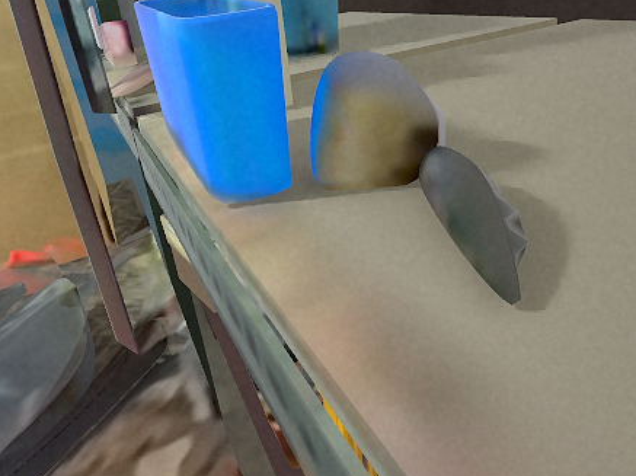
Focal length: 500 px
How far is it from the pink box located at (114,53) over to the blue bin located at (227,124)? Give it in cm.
About 44.8cm
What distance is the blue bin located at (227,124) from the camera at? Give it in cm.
About 16.3cm
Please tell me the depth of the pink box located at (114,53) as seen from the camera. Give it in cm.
About 53.0cm
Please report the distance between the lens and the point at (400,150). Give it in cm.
About 17.4cm
